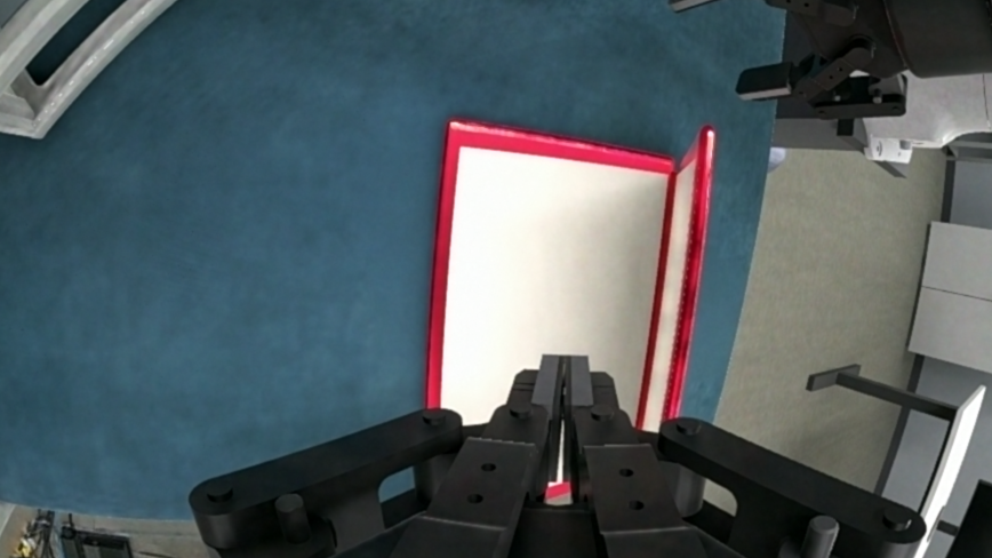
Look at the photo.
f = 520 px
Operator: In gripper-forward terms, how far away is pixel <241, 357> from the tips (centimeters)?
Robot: around 4.4 centimeters
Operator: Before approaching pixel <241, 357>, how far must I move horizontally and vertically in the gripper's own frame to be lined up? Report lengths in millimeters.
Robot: left 144 millimeters; down 13 millimeters
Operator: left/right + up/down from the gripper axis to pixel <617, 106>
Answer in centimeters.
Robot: right 2.8 centimeters; up 10.2 centimeters
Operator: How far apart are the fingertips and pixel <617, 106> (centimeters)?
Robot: around 19.8 centimeters
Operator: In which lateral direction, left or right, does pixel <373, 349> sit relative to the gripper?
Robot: left
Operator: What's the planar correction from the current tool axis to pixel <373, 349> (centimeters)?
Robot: left 9.3 centimeters; down 1.8 centimeters
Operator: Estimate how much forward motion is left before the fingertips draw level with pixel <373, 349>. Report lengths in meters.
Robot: around 0.082 meters
